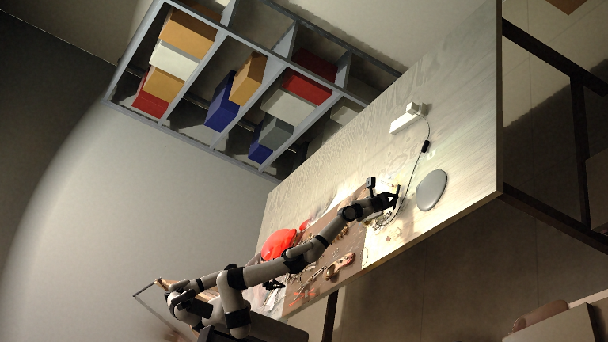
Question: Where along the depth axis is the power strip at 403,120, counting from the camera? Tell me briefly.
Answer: Depth: 3.13 m.

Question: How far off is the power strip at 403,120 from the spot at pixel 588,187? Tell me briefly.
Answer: ~0.95 m

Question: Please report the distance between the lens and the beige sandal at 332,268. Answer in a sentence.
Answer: The depth is 3.17 m.

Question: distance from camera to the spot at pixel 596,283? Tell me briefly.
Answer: Somewhere near 2.77 m.

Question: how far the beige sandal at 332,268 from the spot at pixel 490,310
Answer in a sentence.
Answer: It's about 0.76 m.

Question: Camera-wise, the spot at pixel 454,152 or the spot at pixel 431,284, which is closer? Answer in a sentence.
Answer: The spot at pixel 454,152 is in front.

